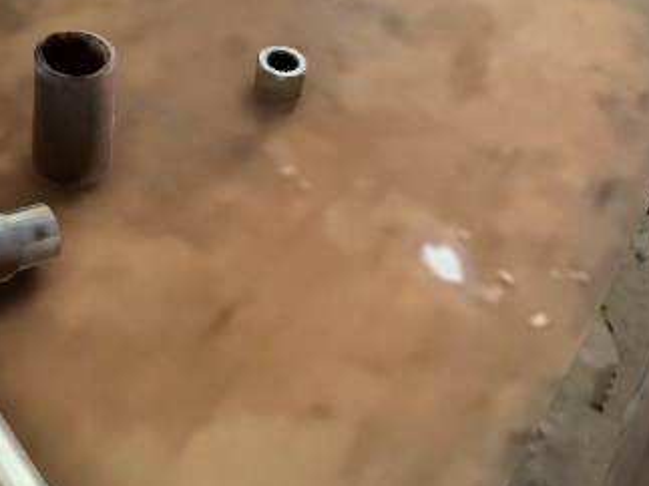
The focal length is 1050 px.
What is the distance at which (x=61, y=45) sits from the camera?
0.883 feet

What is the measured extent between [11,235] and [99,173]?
4.6 cm

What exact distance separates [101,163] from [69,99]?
2.7 cm

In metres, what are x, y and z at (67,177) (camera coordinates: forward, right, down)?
(0.280, -0.069, -0.018)

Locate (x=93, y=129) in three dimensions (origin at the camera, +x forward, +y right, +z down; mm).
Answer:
(271, -60, -30)

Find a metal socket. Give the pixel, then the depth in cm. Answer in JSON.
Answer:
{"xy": [77, 105], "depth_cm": 26.2}

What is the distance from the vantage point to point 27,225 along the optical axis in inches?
9.75

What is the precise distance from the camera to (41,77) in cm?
25.9

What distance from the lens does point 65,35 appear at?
0.267 metres

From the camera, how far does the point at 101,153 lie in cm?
28.0

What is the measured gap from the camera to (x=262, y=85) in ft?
1.051

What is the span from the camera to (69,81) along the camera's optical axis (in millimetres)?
256

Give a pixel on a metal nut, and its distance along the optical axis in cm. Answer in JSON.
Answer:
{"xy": [282, 89], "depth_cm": 31.8}

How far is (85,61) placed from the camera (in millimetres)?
274
